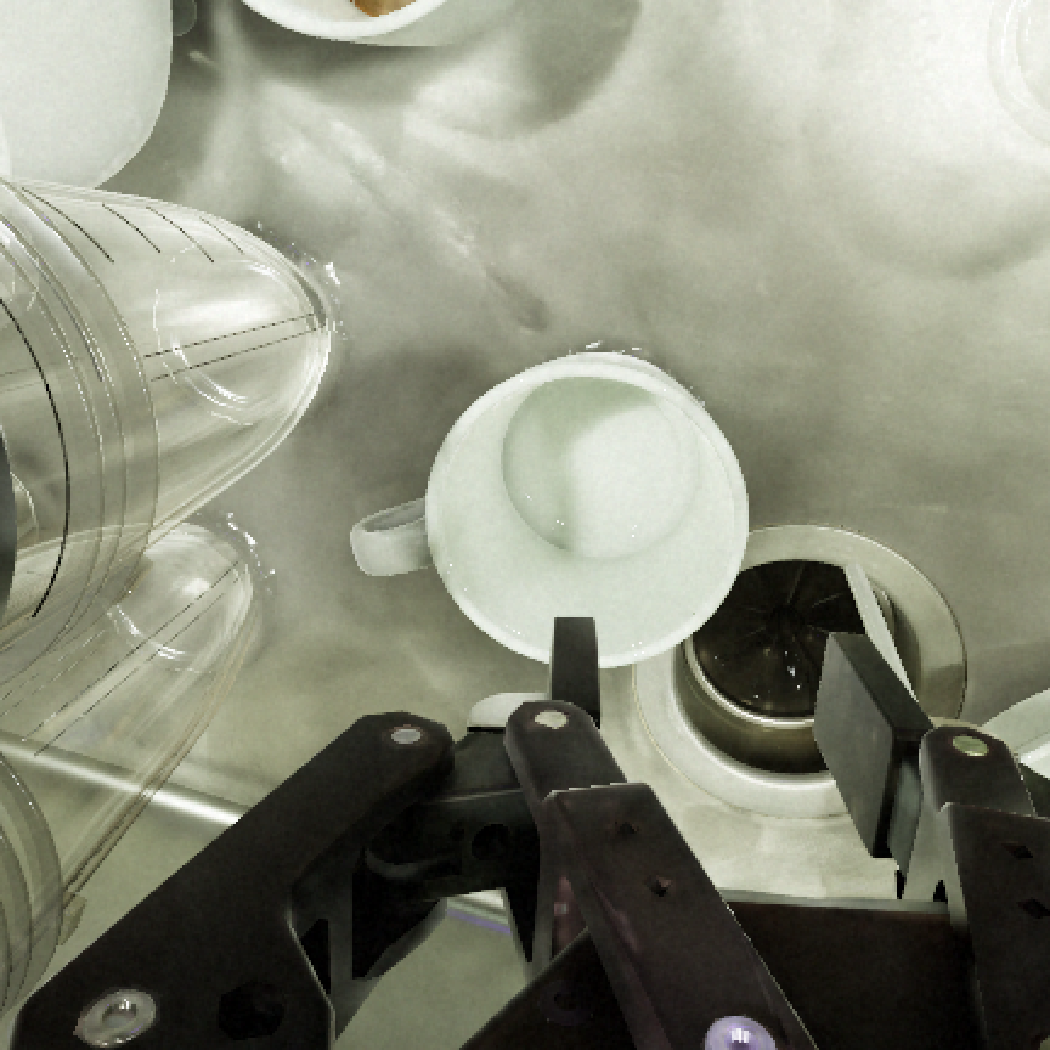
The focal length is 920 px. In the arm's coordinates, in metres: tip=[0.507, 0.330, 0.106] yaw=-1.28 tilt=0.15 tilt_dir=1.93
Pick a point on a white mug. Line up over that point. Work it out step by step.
White mug: at (664, 489)
Going straight down, the gripper lands at: (707, 531)
Error right in the image ≈ -0.013 m
Error up in the image ≈ 0.011 m
Image right, in the arm's axes = (cos(yaw), sin(yaw)) = (cos(-1.28), sin(-1.28)) = (0.287, -0.958)
Image up, in the arm's axes = (-sin(yaw), cos(yaw)) = (0.958, 0.287)
Move = error right × image right + error up × image up = -0.013 × (0.287, -0.958) + 0.011 × (0.958, 0.287) = (0.007, 0.016) m
New position = tip + move = (0.507, 0.330) + (0.007, 0.016) = (0.514, 0.346) m
Distance to move = √(0.007² + 0.016²) = 0.017 m
Lined up before moving (within 0.02 m)? 0.017 < 0.02, so yes
